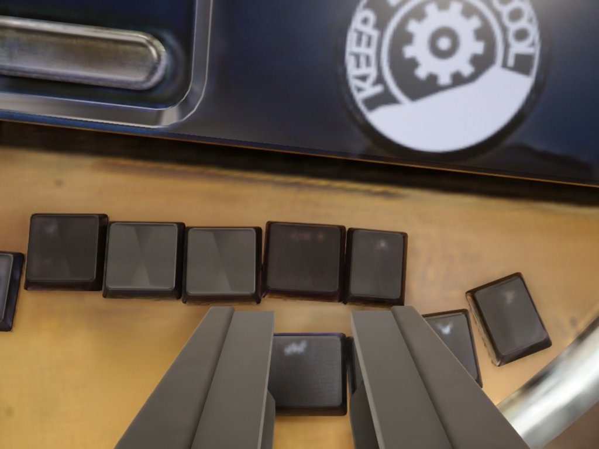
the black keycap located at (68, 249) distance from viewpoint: 12.8 centimeters.
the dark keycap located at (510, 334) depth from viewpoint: 12.5 centimeters.
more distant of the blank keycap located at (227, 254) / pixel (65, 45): The blank keycap located at (227, 254).
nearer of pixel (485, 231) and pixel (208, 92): Pixel (208, 92).
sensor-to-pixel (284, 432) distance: 12.4 centimeters.
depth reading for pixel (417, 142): 11.1 centimeters.
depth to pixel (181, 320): 12.8 centimeters.
